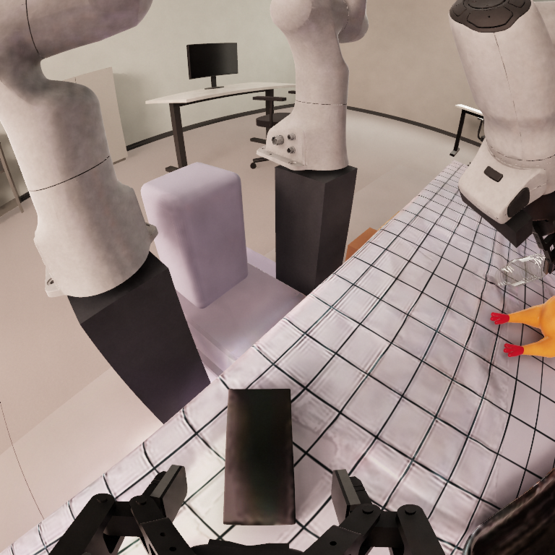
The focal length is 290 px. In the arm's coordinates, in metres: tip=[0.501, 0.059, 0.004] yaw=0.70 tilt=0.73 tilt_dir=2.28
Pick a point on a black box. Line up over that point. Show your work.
Black box: pixel (268, 420)
Where the gripper would land: (260, 482)
Gap right in the picture ≈ 0.004 m
Gap up in the picture ≈ 0.047 m
Picture right, in the arm's axes = (cos(yaw), sin(yaw)) = (cos(0.70), sin(0.70)) = (0.765, 0.644)
Picture up, in the arm's axes = (-sin(yaw), cos(yaw)) = (-0.644, 0.765)
Move = gap right × picture right + gap up × picture up = 0.004 × (0.765, 0.644) + 0.047 × (-0.644, 0.765) = (-0.027, 0.039) m
Target = tip + move = (0.501, 0.059) + (-0.027, 0.039) = (0.474, 0.098) m
Length of the move = √((-0.027)² + 0.039²) = 0.047 m
Lined up before the move (within 0.02 m)? 0.047 ≥ 0.02, so no
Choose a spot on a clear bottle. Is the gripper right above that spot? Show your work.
Clear bottle: pixel (523, 272)
Where the gripper would land: (260, 482)
Gap right in the picture ≈ 0.359 m
Gap up in the picture ≈ 0.206 m
Picture right, in the arm's axes = (cos(yaw), sin(yaw)) = (cos(0.70), sin(0.70)) = (0.765, 0.644)
Picture up, in the arm's axes = (-sin(yaw), cos(yaw)) = (-0.644, 0.765)
Move = gap right × picture right + gap up × picture up = 0.359 × (0.765, 0.644) + 0.206 × (-0.644, 0.765) = (0.142, 0.389) m
Target = tip + move = (0.501, 0.059) + (0.142, 0.389) = (0.643, 0.448) m
Length of the move = √(0.142² + 0.389²) = 0.414 m
Lined up (within 0.02 m)? 0.414 ≥ 0.02, so no
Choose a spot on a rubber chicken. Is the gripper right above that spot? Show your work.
Rubber chicken: pixel (543, 316)
Where the gripper would land: (260, 482)
Gap right in the picture ≈ 0.342 m
Gap up in the picture ≈ 0.129 m
Picture right, in the arm's axes = (cos(yaw), sin(yaw)) = (cos(0.70), sin(0.70)) = (0.765, 0.644)
Picture up, in the arm's axes = (-sin(yaw), cos(yaw)) = (-0.644, 0.765)
Move = gap right × picture right + gap up × picture up = 0.342 × (0.765, 0.644) + 0.129 × (-0.644, 0.765) = (0.179, 0.319) m
Target = tip + move = (0.501, 0.059) + (0.179, 0.319) = (0.680, 0.378) m
Length of the move = √(0.179² + 0.319²) = 0.366 m
Lined up (within 0.02 m)? 0.366 ≥ 0.02, so no
